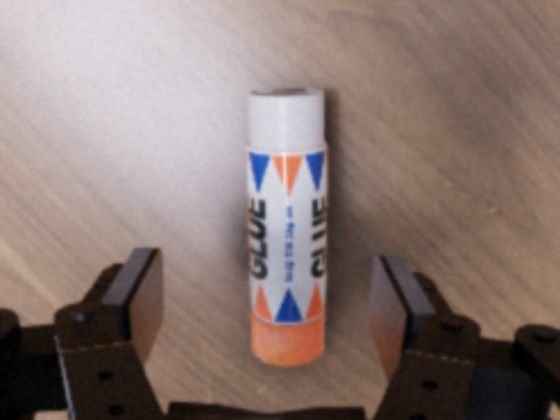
To fit around the glue stick at (282, 250), the fingers should spread 1 in.
The camera depth at the glue stick at (282, 250) is 7 in.
